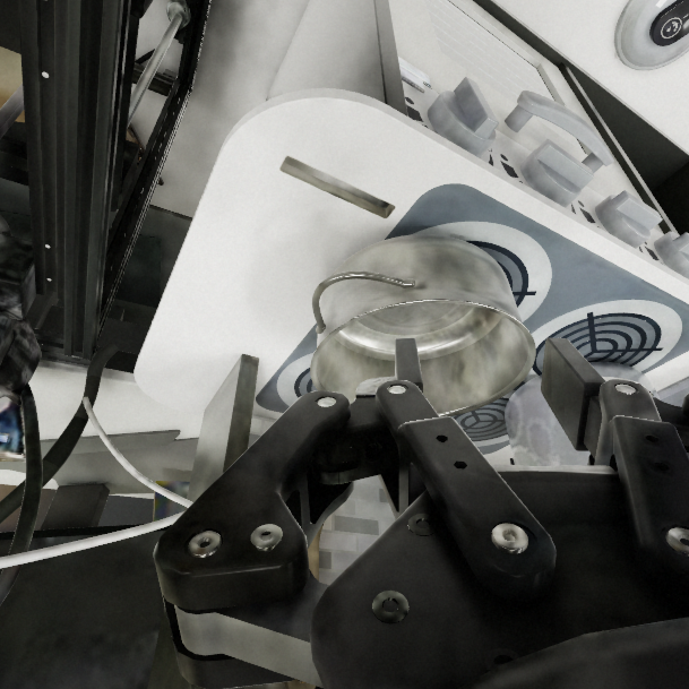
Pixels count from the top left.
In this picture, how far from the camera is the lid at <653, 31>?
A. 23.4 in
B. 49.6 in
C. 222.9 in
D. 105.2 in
A.
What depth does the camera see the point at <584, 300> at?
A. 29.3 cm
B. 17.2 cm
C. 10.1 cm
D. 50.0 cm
A.
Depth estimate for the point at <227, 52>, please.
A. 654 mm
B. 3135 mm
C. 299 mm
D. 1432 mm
A.
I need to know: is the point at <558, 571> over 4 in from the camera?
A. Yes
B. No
B.
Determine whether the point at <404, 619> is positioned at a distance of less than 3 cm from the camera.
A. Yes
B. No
B.
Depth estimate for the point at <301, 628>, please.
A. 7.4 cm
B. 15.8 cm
A.
